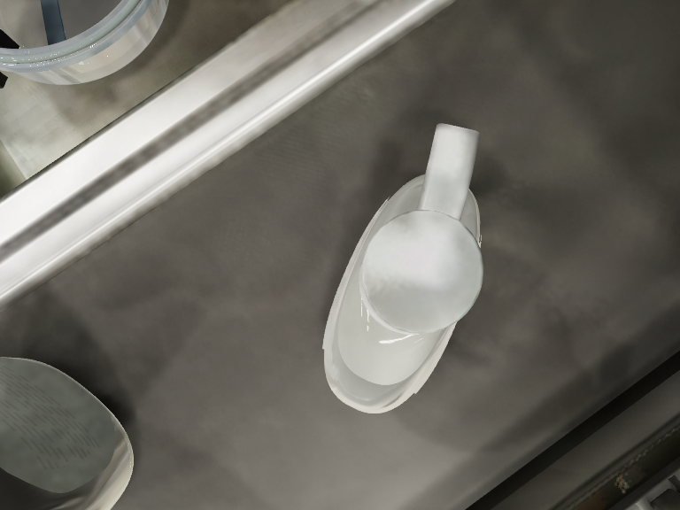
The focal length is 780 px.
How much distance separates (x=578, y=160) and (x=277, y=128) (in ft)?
0.441

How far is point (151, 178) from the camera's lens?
0.344 metres

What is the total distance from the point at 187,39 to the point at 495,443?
0.317 metres

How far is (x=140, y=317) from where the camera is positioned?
0.342 m

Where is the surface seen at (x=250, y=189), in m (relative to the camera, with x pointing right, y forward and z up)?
(-0.040, 0.348, 0.029)

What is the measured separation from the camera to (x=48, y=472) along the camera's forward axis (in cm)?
23.8

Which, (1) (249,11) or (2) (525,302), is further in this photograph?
(1) (249,11)

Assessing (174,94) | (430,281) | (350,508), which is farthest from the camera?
(174,94)

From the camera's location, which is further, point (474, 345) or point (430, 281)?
point (474, 345)

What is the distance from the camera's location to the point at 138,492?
0.333 m

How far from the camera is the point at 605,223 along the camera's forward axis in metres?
0.341

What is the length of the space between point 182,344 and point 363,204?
100mm

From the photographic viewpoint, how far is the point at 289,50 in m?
0.353

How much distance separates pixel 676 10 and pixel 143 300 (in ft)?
0.891

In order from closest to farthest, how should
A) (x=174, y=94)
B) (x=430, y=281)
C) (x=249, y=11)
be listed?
(x=430, y=281) → (x=174, y=94) → (x=249, y=11)

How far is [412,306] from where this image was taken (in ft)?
0.569

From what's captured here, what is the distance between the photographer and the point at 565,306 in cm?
33.7

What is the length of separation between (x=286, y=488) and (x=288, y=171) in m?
0.137

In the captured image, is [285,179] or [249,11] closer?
[285,179]

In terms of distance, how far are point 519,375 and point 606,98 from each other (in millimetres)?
129

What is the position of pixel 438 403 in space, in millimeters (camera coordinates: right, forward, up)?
(42, 334, -63)

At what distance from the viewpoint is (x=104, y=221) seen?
0.342m

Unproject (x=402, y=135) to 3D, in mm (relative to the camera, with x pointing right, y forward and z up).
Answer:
(28, 349, 54)
